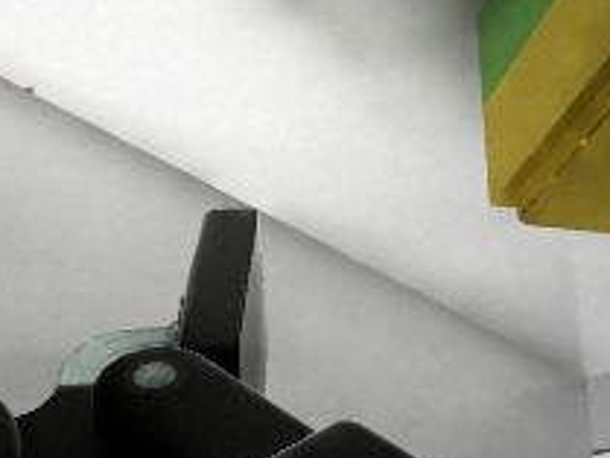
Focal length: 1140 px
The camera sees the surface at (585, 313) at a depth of 344 mm.
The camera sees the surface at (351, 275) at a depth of 302 mm.
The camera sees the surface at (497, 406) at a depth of 346 mm.
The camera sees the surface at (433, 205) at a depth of 277 mm.
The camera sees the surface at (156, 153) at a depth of 253 mm.
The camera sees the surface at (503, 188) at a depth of 186 mm.
